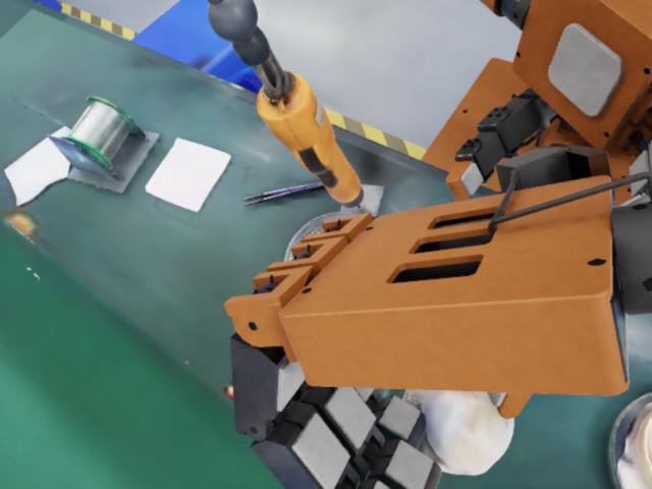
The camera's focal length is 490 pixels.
Query: Measure the round metal tin near x=620, y=457 to the white paper sheet near x=181, y=183, straight line.
Result: 536 mm.
Query: Measure the metal tweezers near x=304, y=188 to the spot at pixel x=240, y=209, straight line.
Result: 82 mm.
Query: Measure the spot at pixel x=20, y=62 to the solder reel stand near x=103, y=144, straight line.
Result: 368 mm.
Query: Measure the spot at pixel x=625, y=487 to the spot at pixel x=406, y=222, straight line.
Result: 284 mm.
Query: Measure the spot at pixel x=113, y=243 to the spot at pixel x=216, y=315, straight line.
Result: 182 mm.
